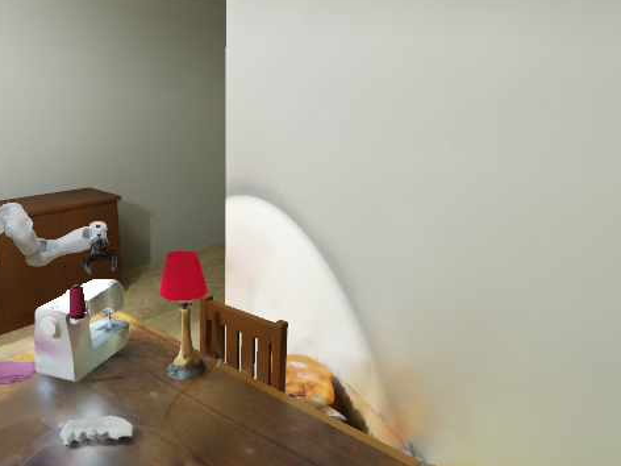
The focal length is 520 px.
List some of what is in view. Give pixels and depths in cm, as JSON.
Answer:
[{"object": "white sewing machine", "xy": [100, 340], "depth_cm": 198.3}, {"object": "rope wrapped lamp", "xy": [188, 363], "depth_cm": 192.9}, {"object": "white ridged block", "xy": [86, 427], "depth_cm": 156.5}]

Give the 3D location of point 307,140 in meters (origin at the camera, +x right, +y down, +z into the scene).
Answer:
(-0.015, -0.416, 2.310)

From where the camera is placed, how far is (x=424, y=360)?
215.3cm

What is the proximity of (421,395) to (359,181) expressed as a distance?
0.942m

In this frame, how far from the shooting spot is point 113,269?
7.548 ft

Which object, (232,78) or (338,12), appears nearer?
(338,12)

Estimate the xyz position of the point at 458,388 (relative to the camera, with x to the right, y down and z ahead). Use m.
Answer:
(0.592, 0.624, 2.079)

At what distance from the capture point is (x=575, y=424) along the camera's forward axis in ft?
5.981

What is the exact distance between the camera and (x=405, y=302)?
2.158 m

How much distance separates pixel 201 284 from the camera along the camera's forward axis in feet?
6.103

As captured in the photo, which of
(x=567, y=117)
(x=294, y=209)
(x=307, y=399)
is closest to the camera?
(x=567, y=117)

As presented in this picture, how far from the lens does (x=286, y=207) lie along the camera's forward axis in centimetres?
246.6

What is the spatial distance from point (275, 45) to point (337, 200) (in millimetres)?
757

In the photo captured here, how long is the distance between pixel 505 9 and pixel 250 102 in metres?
1.219

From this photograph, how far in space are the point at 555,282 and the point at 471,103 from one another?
686 millimetres

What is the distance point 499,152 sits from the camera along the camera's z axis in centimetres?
180.4

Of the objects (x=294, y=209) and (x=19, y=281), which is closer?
(x=294, y=209)

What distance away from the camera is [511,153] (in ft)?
5.841
